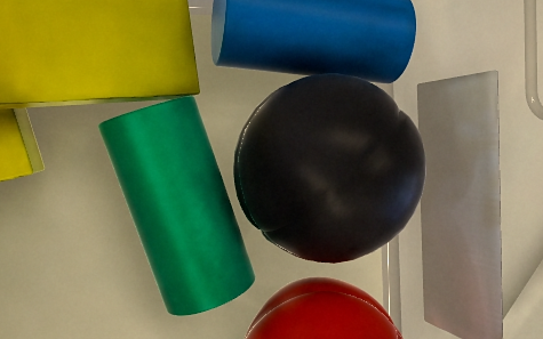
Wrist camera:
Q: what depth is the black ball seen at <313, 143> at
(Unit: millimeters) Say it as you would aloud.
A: one hundred thirty-three millimetres
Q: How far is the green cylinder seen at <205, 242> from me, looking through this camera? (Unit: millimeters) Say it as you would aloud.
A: one hundred fifty millimetres
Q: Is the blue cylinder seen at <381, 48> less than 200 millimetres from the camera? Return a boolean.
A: true
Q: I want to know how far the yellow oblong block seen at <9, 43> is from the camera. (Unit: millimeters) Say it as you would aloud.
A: one hundred thirty millimetres
